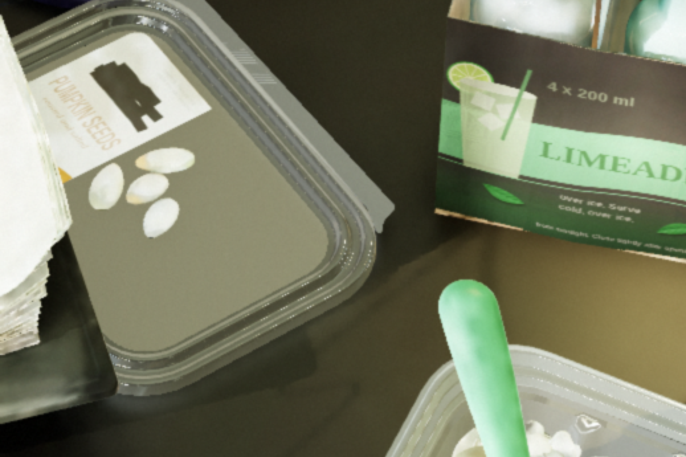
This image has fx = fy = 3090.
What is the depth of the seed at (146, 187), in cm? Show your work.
Physical size ~ 1.8 cm
Edges: (126, 198), (166, 178)
Size in pixels = sqrt((166 - 126)**2 + (198 - 178)**2) = 45 px
Depth = focal length * physical size / size in pixels = 3090 * 1.8 / 45 = 123.6 cm
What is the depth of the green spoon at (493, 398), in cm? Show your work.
Physical size ~ 1.8 cm
Edges: (469, 406), (517, 392)
Size in pixels = sqrt((517 - 469)**2 + (406 - 392)**2) = 50 px
Depth = focal length * physical size / size in pixels = 3090 * 1.8 / 50 = 111.2 cm
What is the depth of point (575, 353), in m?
1.156
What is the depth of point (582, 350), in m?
1.157
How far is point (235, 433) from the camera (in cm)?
112.6
